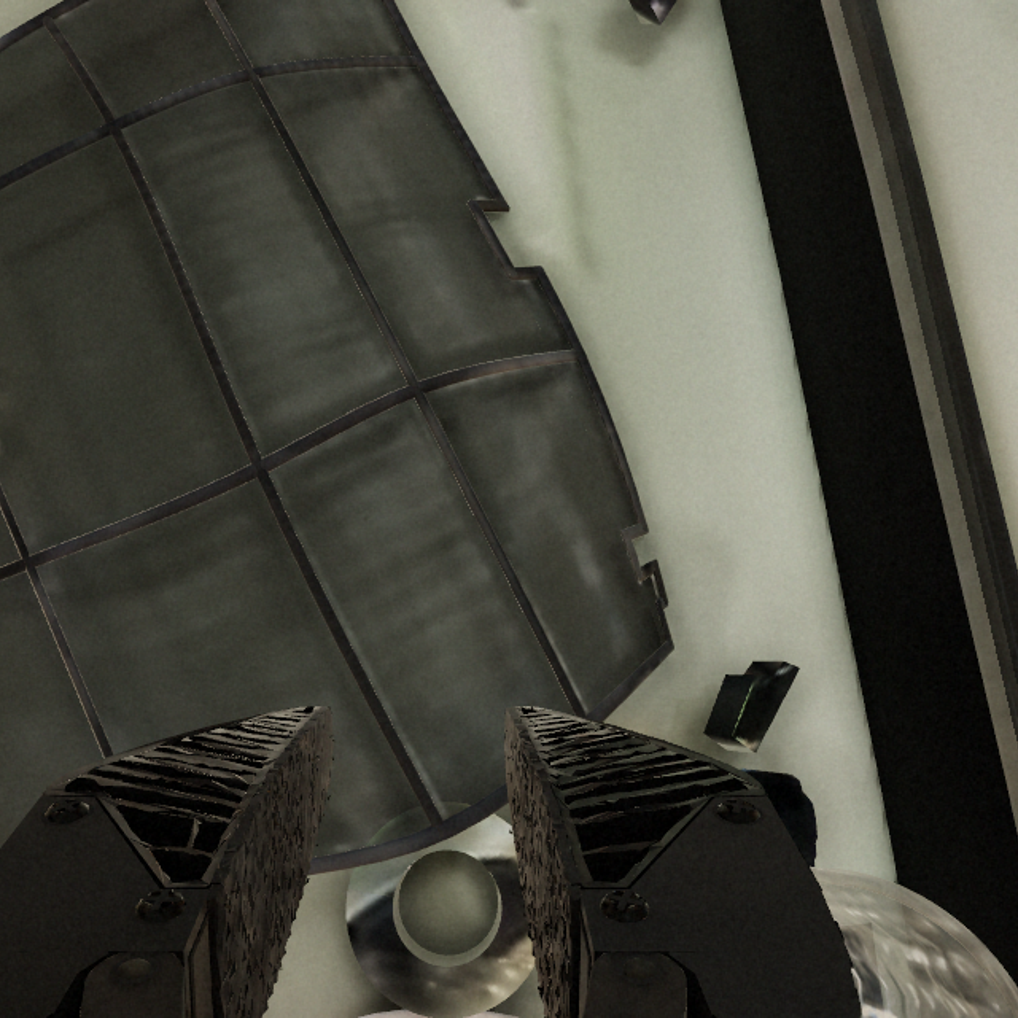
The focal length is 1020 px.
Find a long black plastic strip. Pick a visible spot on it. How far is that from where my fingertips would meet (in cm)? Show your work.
Where the fingertips would meet: at (419, 733), depth: about 17.0 cm
Long black plastic strip: at (877, 368), depth: about 28.9 cm
Ahead = object depth - fingertip depth = 28.9 - 17.0 = 11.9 cm
Right of the fingertips: about 12.7 cm
Down from the fingertips: about -7.8 cm
Distance = sqrt(ahead^2 + right^2 + down^2) = sqrt(11.9^2 + 12.7^2 + (-7.8)^2) = 19.1 cm
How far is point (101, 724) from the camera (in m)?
0.271
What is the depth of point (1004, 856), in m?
0.245
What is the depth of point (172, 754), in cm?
13.4
